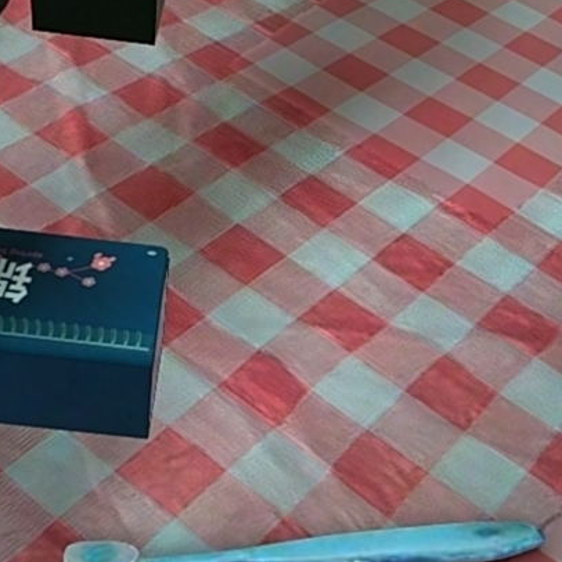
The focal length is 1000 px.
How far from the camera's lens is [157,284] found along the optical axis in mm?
324

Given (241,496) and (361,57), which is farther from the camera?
(361,57)

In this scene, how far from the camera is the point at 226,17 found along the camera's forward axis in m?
0.648

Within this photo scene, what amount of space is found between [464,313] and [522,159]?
142 mm

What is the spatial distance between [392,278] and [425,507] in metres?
0.131

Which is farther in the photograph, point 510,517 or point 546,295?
point 546,295

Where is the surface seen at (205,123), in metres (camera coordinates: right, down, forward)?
(-0.042, -0.088, 0.560)

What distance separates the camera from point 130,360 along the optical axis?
304 millimetres

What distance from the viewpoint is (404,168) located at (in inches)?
21.99

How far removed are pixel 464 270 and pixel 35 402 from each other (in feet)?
0.838

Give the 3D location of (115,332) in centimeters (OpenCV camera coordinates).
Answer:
(-5.1, 1.6, 30.7)

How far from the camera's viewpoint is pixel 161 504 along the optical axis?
14.89 inches

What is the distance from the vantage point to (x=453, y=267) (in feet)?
1.653

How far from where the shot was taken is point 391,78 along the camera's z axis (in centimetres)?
62.4

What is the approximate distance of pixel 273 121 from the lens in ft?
1.877

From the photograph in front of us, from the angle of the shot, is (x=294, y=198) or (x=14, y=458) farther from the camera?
(x=294, y=198)

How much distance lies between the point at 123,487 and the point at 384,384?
12.6 cm
